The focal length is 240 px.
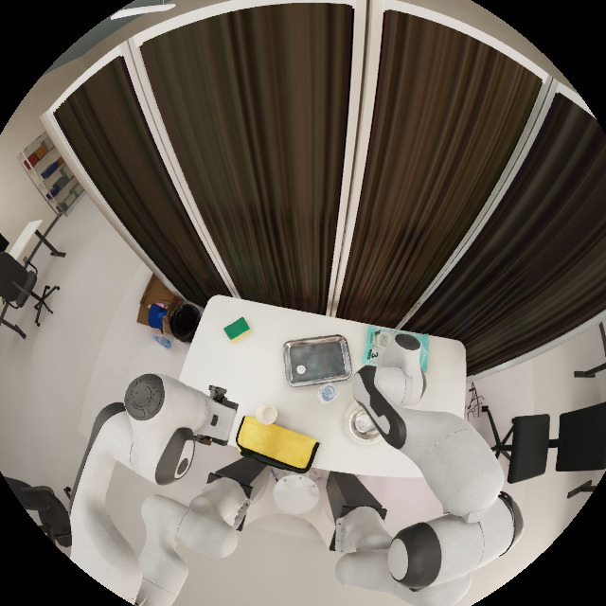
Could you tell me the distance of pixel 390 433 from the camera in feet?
1.133

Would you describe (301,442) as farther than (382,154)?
Yes

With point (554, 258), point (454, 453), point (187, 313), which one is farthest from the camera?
point (187, 313)

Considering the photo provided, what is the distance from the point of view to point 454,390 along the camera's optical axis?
81.4 centimetres

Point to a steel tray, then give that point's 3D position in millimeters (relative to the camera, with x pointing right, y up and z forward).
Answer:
[319, 353], at (65, -198, 916)

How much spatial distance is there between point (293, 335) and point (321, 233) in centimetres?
42.4

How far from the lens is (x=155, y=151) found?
0.489 m

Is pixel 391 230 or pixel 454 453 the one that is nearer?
pixel 454 453

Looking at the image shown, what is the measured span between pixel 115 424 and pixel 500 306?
3.586 ft

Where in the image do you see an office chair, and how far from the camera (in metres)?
(520, 459), 0.770 metres

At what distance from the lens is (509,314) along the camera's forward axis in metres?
0.620

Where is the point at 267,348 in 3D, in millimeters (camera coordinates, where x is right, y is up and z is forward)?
(-141, -183, 931)

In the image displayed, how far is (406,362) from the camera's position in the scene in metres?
0.511

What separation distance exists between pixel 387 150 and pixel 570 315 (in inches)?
27.56

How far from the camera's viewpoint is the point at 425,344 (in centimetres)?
89.3

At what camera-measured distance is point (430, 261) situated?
2.798ft

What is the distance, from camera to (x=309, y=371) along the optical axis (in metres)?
0.884

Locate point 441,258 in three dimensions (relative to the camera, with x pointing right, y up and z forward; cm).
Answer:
(55.1, 17.9, 82.7)

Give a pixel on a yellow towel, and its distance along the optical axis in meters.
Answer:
(289, 449), 0.737 meters

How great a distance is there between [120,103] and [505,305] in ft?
4.431
